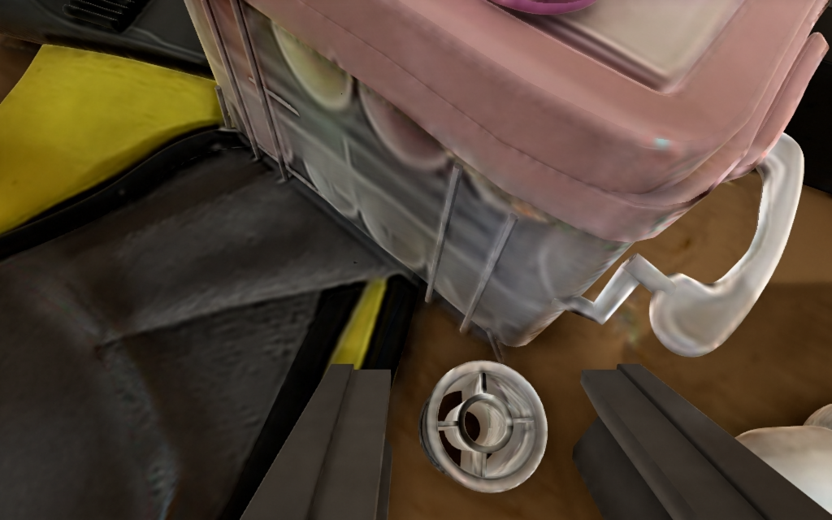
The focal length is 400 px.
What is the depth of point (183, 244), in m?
0.121
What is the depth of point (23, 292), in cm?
11.5
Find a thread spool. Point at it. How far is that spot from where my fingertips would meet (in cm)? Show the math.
Where the fingertips would meet: pixel (483, 414), depth ≈ 8.4 cm
Thread spool: pixel (484, 394), depth ≈ 8.3 cm
Ahead = object depth - fingertip depth = 8.3 - 8.4 = -0.1 cm
Right of the fingertips ≈ 0.0 cm
Down from the fingertips ≈ -0.4 cm
Total distance = √(ahead² + right² + down²) = √((-0.1)² + 0.0² + (-0.4)²) = 0.4 cm
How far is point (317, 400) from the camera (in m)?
0.069
